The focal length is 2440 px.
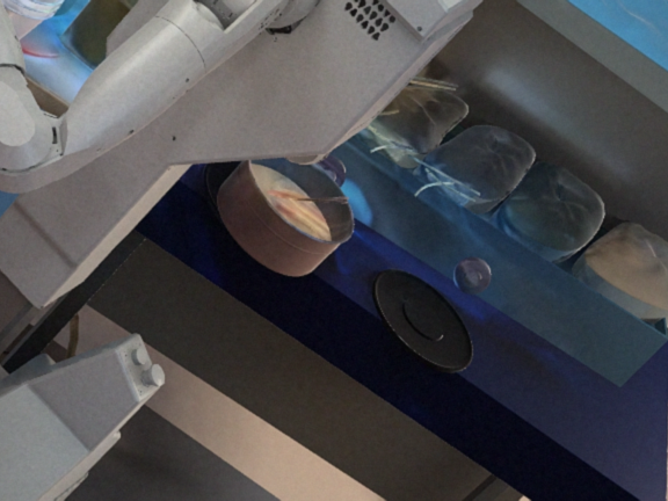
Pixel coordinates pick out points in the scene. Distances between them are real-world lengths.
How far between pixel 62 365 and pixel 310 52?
0.802 metres

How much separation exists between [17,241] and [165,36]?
70.0 cm

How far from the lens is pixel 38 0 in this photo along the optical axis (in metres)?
4.262

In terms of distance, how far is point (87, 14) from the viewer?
4435mm

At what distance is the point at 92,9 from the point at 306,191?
526 mm

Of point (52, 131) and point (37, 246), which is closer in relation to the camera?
point (52, 131)

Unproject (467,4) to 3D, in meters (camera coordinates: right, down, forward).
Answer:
(0.205, -0.377, 3.739)

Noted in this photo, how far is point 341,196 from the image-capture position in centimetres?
453.4

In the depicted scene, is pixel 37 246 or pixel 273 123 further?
pixel 37 246

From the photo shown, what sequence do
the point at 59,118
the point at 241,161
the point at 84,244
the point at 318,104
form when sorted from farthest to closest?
the point at 241,161 > the point at 84,244 > the point at 318,104 > the point at 59,118

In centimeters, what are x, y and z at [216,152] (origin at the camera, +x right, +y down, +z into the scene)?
(-18.8, -15.6, 389.7)

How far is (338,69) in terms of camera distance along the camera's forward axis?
376.9 centimetres

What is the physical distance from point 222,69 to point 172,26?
304 mm

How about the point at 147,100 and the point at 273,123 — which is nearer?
the point at 147,100

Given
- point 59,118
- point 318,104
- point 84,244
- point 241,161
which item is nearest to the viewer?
point 59,118

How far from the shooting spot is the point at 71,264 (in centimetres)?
407.8

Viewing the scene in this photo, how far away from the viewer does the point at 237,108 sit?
385.8 cm

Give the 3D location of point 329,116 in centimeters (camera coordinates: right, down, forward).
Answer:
(-0.6, -20.8, 379.9)

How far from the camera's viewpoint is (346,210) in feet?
14.829

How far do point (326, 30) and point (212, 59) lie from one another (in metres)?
0.249

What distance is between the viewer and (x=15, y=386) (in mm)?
4235

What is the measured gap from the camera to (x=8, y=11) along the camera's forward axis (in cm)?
426.2

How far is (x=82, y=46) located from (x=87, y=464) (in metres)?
0.760
